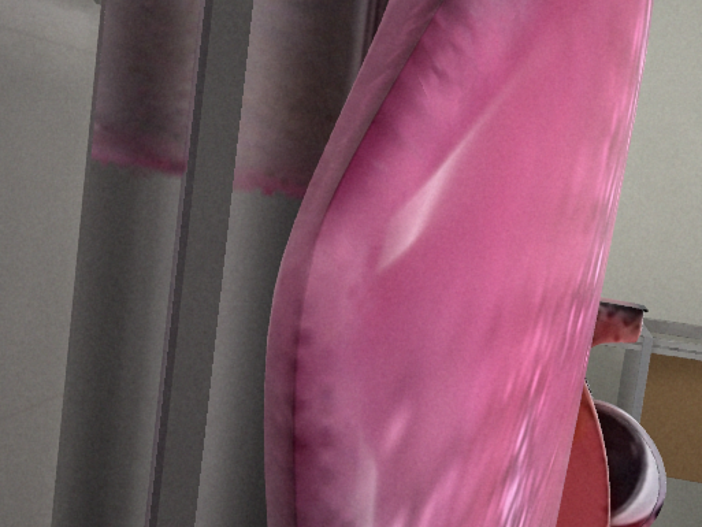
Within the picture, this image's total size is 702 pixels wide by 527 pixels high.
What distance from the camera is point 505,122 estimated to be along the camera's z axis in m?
0.082

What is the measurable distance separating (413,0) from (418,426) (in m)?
0.037

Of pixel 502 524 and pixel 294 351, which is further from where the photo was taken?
pixel 502 524

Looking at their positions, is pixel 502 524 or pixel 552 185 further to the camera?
pixel 502 524

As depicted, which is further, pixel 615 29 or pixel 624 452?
pixel 624 452

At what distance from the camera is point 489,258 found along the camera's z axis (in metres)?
0.082

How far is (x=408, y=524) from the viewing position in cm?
7.9

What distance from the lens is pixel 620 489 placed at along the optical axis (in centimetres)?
65.6

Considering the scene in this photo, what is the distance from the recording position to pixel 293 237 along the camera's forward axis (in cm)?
6.2

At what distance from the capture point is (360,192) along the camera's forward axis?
0.063 m

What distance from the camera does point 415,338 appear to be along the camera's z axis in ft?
0.227

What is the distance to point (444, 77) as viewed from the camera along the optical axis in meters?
0.075

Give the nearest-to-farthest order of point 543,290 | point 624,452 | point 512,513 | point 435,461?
point 435,461 → point 543,290 → point 512,513 → point 624,452

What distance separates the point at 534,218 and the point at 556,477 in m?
0.088

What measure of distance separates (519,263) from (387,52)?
0.025 m

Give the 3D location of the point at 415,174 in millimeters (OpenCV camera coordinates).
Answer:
(4, -6, 67)

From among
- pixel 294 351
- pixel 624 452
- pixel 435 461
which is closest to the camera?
pixel 294 351

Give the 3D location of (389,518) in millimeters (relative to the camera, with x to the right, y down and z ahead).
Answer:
(3, 19, 75)

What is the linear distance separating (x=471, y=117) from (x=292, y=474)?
0.030 metres

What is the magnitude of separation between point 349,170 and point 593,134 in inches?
2.21

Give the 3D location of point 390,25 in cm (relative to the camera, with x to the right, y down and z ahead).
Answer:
(0.3, -2.0, 8.4)

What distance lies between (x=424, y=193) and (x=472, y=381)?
24 millimetres

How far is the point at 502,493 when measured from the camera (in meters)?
0.118
